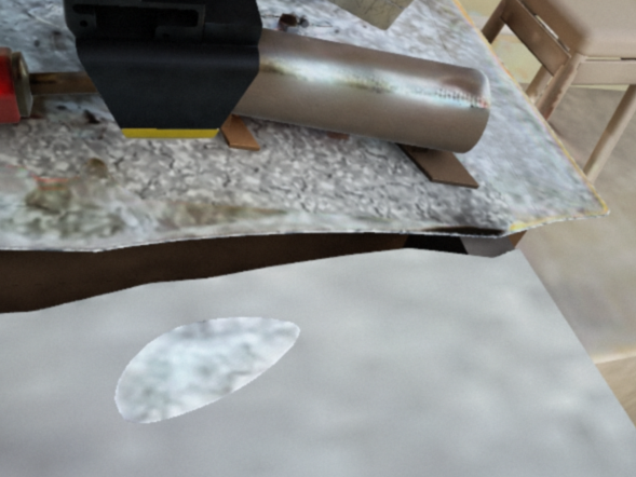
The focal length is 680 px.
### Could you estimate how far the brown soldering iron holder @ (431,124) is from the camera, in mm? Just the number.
332

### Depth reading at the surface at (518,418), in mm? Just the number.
274

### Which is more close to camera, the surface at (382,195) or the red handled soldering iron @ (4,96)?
red handled soldering iron @ (4,96)

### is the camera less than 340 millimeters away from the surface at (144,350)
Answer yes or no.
Yes.

